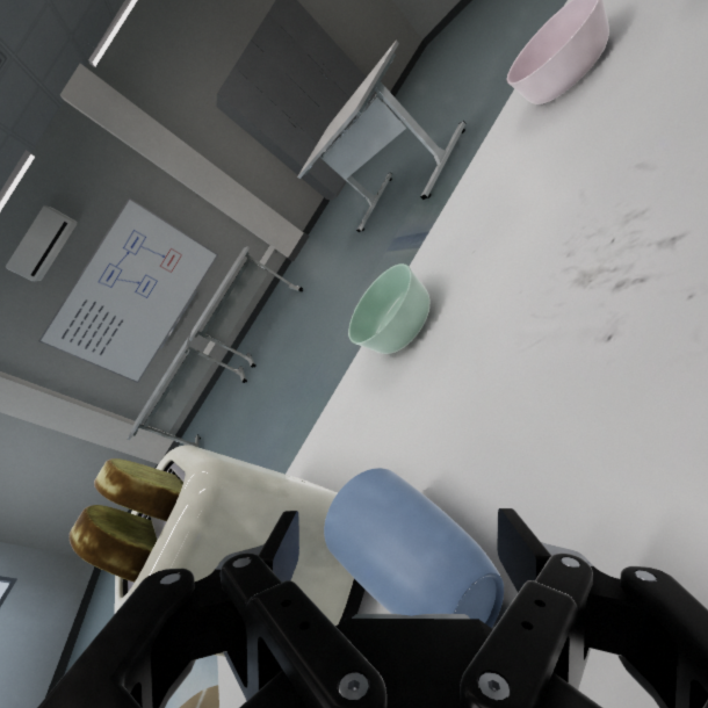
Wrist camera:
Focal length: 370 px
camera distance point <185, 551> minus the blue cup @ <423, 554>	46 millimetres.
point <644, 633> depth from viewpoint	91 millimetres.
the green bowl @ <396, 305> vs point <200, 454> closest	Point <200, 454>.
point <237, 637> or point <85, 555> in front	Point <237, 637>.
